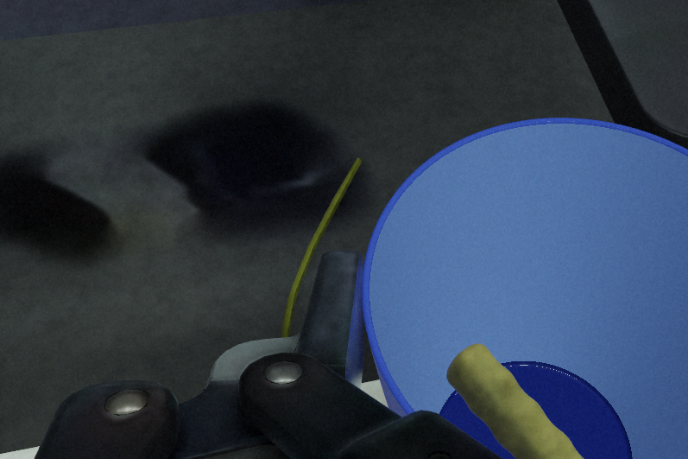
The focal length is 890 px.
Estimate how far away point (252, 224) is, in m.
1.20
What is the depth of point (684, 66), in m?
0.27
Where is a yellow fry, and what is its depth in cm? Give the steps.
Location: (524, 421)
Endpoints: (492, 432), (530, 397)
Size in the image = √((530 - 492)² + (432 - 397)²) = 52 px
Physical size ≈ 1.2 cm
Distance from the camera = focal length × physical size / size in the image = 890 × 1.2 / 52 = 20.5 cm
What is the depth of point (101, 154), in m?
1.26
